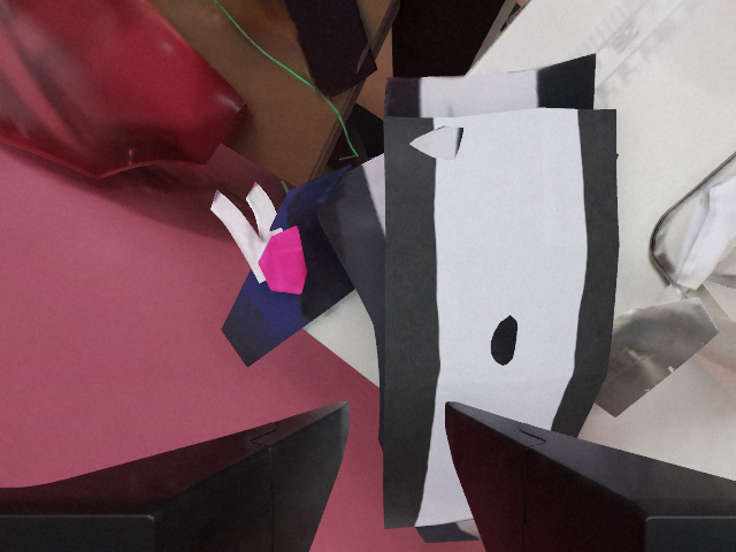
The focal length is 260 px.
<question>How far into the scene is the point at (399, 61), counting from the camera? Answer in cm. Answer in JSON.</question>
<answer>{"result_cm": 48.6}</answer>
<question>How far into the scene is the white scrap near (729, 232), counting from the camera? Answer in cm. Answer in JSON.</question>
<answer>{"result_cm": 9.5}</answer>
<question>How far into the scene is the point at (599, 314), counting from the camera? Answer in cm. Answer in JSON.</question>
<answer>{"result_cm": 9.3}</answer>
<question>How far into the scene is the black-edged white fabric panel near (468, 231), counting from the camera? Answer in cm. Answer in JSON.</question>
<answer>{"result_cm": 9.6}</answer>
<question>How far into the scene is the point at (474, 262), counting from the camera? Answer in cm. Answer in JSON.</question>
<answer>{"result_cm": 9.5}</answer>
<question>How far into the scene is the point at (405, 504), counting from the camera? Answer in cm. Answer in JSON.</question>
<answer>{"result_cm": 13.0}</answer>
